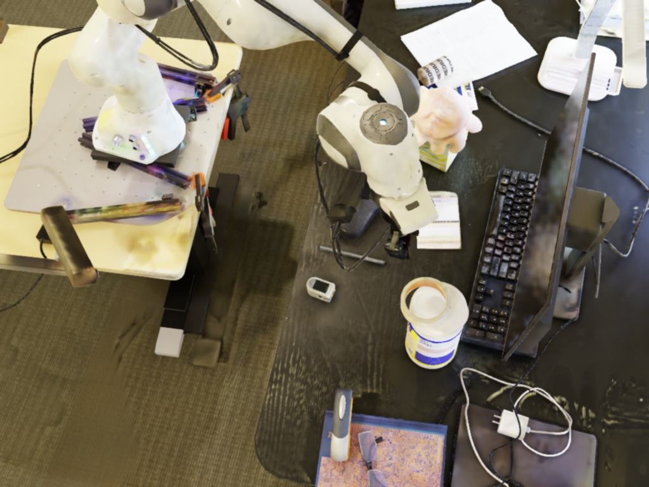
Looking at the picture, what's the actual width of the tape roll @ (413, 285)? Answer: Edge to edge, the tape roll @ (413, 285) spans 0.09m.
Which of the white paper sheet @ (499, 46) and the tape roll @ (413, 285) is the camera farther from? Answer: Out of the white paper sheet @ (499, 46) and the tape roll @ (413, 285), the one further from the camera is the white paper sheet.
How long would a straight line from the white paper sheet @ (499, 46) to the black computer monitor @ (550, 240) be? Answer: distance from the white paper sheet @ (499, 46) to the black computer monitor @ (550, 240) is roughly 0.83m
